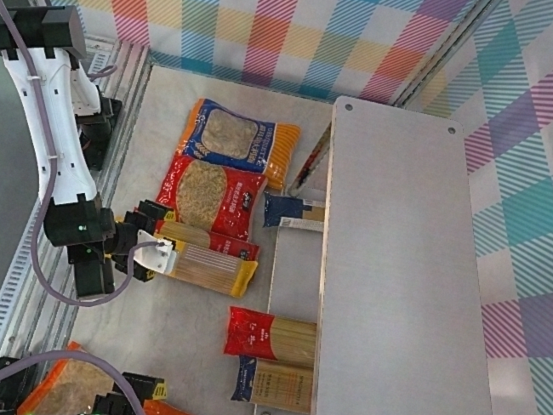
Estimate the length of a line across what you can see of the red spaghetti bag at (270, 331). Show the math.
True size ~ 7.9 cm
Edges: (267, 358), (273, 314)
Size in the image = sqrt((273 - 267)**2 + (358 - 314)**2) = 44 px
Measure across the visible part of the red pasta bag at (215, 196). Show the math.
True size ~ 22.4 cm
Edges: (162, 182), (255, 208)
Size in the image = sqrt((255 - 162)**2 + (208 - 182)**2) = 97 px
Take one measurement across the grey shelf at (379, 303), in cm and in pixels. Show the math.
True size ~ 35.0 cm
Edges: (270, 290), (482, 317)
Size in the image = sqrt((482 - 270)**2 + (317 - 290)**2) = 214 px
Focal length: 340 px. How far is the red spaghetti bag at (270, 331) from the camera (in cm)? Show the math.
Distance = focal length * true size / size in the image = 340 * 7.9 / 44 = 61.0 cm
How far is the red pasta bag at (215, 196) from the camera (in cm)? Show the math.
Distance = focal length * true size / size in the image = 340 * 22.4 / 97 = 78.5 cm
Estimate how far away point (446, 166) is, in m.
0.492
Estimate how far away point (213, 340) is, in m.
0.700
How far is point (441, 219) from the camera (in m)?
0.459
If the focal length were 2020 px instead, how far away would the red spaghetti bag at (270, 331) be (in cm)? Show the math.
Distance = focal length * true size / size in the image = 2020 * 7.9 / 44 = 362.7 cm
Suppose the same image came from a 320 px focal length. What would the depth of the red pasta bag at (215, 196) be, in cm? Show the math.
Distance = focal length * true size / size in the image = 320 * 22.4 / 97 = 73.9 cm
